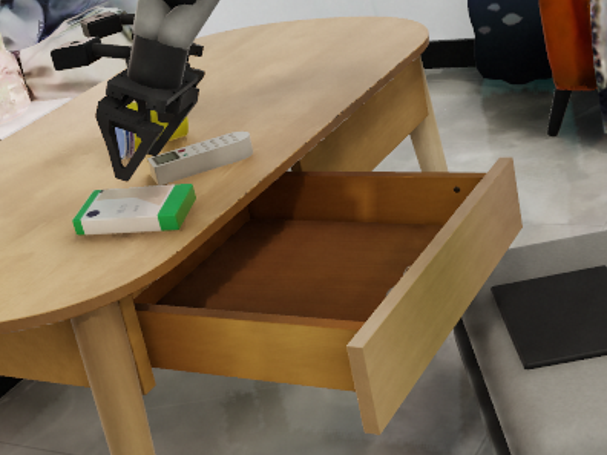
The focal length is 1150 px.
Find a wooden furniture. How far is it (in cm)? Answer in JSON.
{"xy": [333, 229], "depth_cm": 139.0}
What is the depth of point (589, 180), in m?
2.190
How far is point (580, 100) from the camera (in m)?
2.604
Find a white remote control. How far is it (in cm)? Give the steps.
Location: (164, 164)
Edge pixels: (150, 172), (251, 142)
Size in the image = √((251 − 150)² + (172 − 142)²) = 105 px
Physical size ≈ 12.4 cm
Depth = focal length × physical size / size in the image = 1150 × 12.4 / 105 = 135.8 cm
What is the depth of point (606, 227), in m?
1.991
